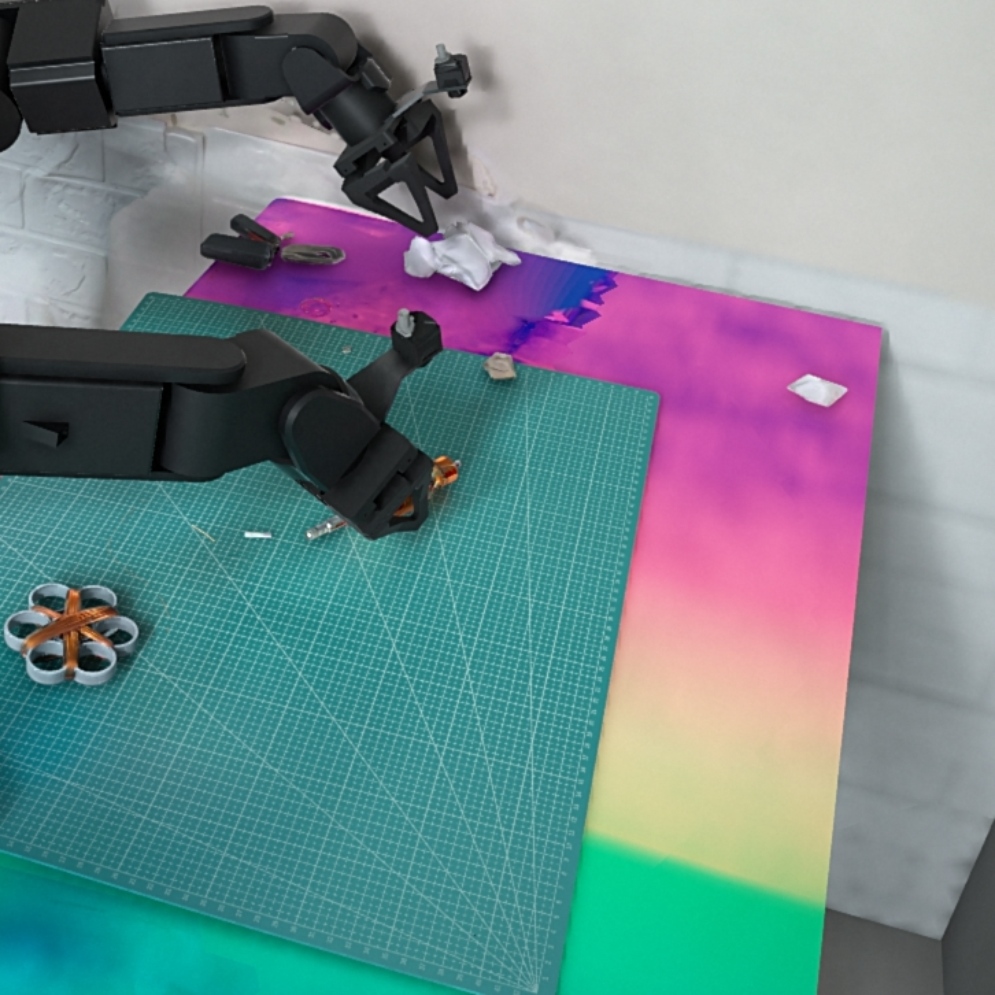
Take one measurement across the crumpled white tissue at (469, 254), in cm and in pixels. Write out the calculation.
Actual size ≈ 10.1 cm
Edge pixels: (411, 242), (515, 264)
Size in pixels = √((515 − 411)² + (264 − 242)²) = 106 px
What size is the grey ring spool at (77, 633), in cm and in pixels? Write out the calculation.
Actual size ≈ 8.1 cm
Edge pixels: (4, 633), (138, 633)
Size in pixels = 138 − 4 = 134 px
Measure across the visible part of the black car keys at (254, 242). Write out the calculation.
Actual size ≈ 6.6 cm
Edge pixels: (212, 233), (279, 248)
Size in pixels = √((279 − 212)² + (248 − 233)²) = 69 px
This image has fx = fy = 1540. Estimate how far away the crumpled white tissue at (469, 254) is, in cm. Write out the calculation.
Distance = focal length × actual size / size in pixels = 1540 × 10.1 / 106 = 146.7 cm
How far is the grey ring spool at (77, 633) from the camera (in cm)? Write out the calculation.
Distance = focal length × actual size / size in pixels = 1540 × 8.1 / 134 = 93.1 cm
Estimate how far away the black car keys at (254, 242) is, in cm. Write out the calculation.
Distance = focal length × actual size / size in pixels = 1540 × 6.6 / 69 = 147.3 cm
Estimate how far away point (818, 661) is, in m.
1.022
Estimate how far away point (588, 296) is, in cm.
141.1
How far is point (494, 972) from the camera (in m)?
0.795
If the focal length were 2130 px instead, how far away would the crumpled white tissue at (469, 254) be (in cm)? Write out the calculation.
Distance = focal length × actual size / size in pixels = 2130 × 10.1 / 106 = 203.0 cm
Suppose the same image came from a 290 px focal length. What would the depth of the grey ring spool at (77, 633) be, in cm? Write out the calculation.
Distance = focal length × actual size / size in pixels = 290 × 8.1 / 134 = 17.5 cm
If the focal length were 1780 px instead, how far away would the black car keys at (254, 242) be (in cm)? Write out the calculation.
Distance = focal length × actual size / size in pixels = 1780 × 6.6 / 69 = 170.3 cm
